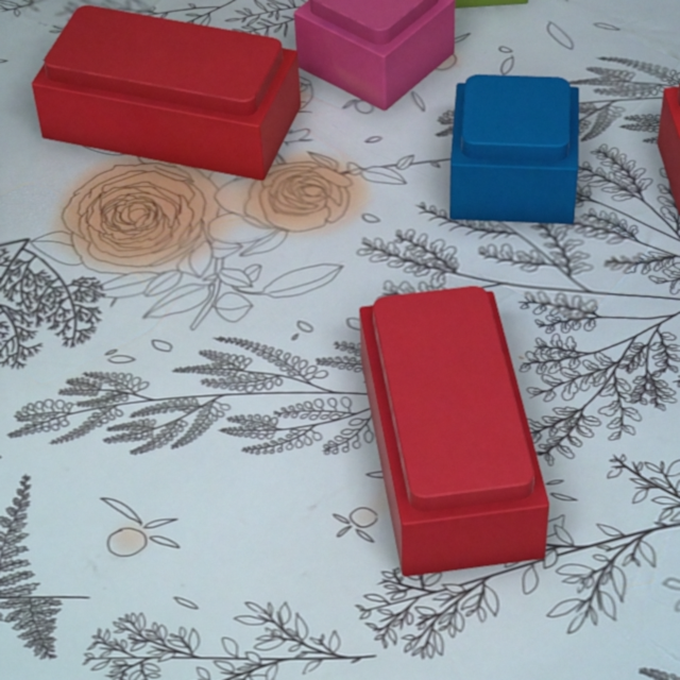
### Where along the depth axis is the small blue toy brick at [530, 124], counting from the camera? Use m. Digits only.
0.471

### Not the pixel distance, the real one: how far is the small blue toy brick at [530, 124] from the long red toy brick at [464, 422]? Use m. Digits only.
0.098

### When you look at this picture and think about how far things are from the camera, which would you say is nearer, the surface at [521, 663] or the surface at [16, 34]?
surface at [521, 663]

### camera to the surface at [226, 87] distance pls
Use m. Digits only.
0.485

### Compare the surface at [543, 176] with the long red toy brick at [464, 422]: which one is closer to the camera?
long red toy brick at [464, 422]

